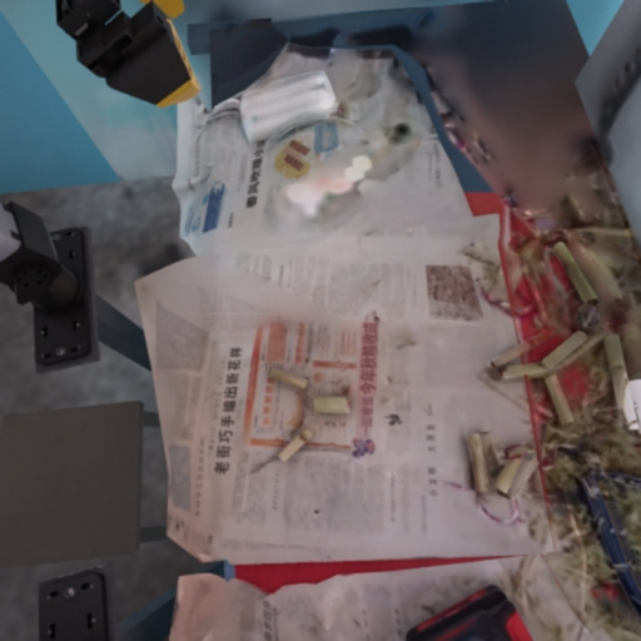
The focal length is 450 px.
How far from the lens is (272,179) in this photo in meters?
0.695

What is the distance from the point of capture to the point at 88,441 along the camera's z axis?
870 millimetres

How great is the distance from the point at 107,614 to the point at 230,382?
0.287 meters

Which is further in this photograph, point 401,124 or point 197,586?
point 401,124

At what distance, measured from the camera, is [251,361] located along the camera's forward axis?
0.597 meters

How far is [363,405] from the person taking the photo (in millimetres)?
574

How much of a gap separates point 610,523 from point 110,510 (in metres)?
0.795

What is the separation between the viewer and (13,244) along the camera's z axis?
47.4cm

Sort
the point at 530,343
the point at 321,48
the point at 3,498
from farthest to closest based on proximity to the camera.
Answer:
the point at 3,498 → the point at 321,48 → the point at 530,343

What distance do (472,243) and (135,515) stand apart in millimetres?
755

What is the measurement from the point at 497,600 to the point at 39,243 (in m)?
0.637

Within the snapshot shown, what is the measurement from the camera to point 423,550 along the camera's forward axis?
516 millimetres

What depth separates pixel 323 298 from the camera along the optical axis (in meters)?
0.625

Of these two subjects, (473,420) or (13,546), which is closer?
(473,420)

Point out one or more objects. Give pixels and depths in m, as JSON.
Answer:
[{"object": "loose reed tube", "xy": [301, 440], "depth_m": 0.548}, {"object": "newspaper sheets", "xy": [312, 309], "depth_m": 0.620}]

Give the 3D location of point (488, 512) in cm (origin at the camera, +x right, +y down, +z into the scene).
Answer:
(19.9, 22.7, 52.7)

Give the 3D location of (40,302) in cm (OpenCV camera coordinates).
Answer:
(-36.0, -2.3, 57.4)

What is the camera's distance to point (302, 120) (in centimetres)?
71.8
